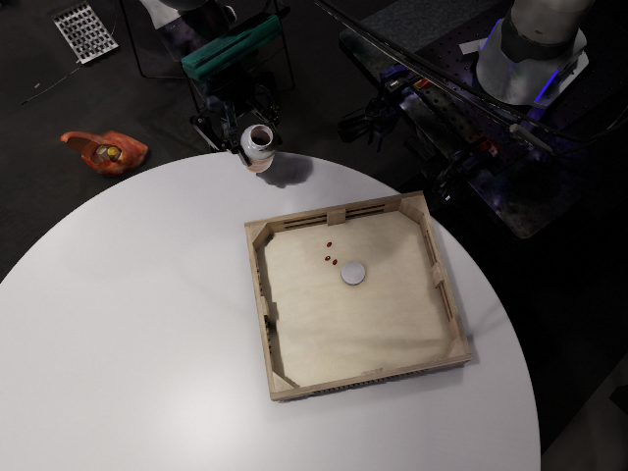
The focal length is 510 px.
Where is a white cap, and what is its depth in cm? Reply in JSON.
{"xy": [356, 273], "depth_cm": 82.7}
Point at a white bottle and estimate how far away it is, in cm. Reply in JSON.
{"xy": [260, 140], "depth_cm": 81.0}
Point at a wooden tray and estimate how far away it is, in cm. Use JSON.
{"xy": [292, 274], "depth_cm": 83.9}
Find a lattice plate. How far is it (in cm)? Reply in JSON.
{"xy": [90, 43], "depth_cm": 231.9}
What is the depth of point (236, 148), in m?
0.750
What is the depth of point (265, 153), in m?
0.754
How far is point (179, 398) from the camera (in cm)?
77.2
